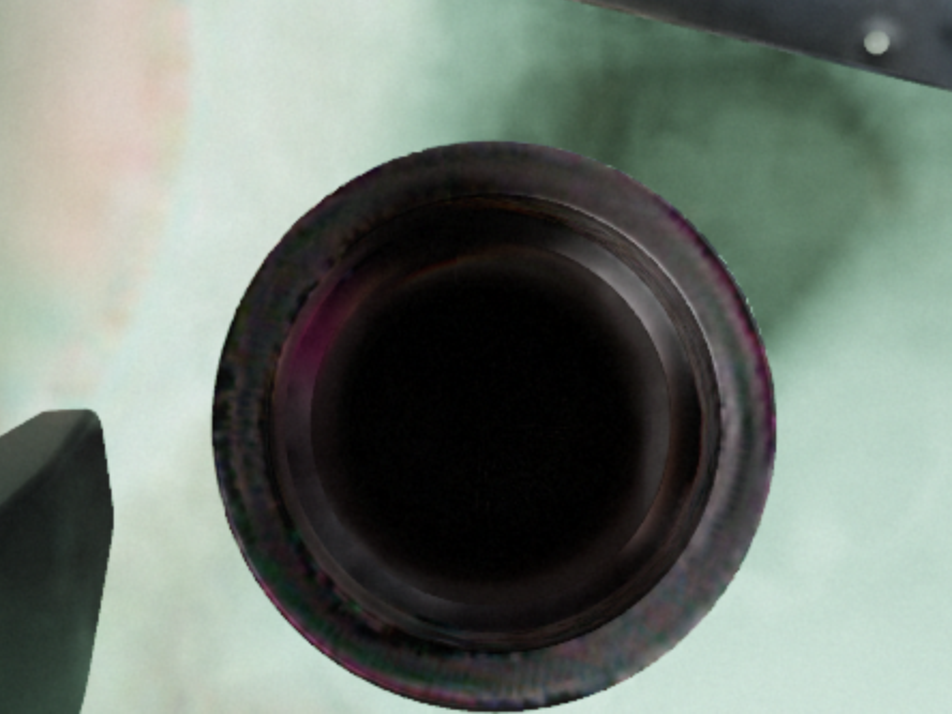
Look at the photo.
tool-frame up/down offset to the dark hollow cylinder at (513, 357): Down by 4 cm.
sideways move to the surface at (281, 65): Left by 3 cm.
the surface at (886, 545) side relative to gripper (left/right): Right.
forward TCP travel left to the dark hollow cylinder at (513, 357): 9 cm.
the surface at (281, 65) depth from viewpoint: 24 cm.
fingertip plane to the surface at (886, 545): 9 cm.
